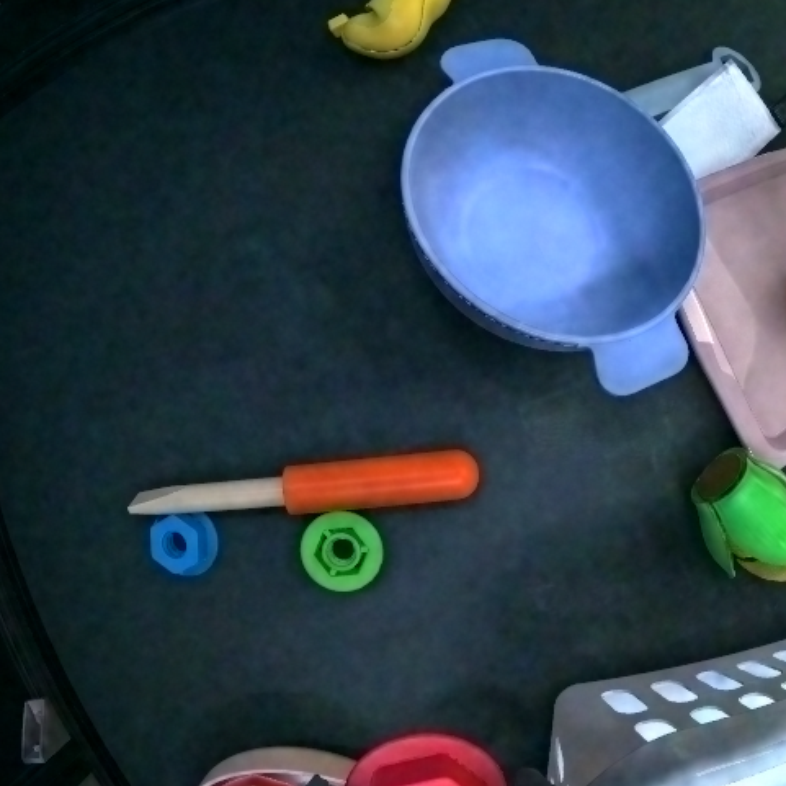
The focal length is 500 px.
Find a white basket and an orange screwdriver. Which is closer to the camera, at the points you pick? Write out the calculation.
White basket: at (711, 737), depth ≈ 11.0 cm
Orange screwdriver: at (376, 481), depth ≈ 19.3 cm
Comparison: 11.0 < 19.3
Closer: white basket
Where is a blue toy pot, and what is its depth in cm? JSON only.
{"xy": [569, 180], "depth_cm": 20.5}
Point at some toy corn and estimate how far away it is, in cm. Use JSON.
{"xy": [763, 525], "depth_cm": 17.0}
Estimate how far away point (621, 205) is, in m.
0.197
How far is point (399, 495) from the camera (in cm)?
19.4
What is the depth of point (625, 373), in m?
0.159
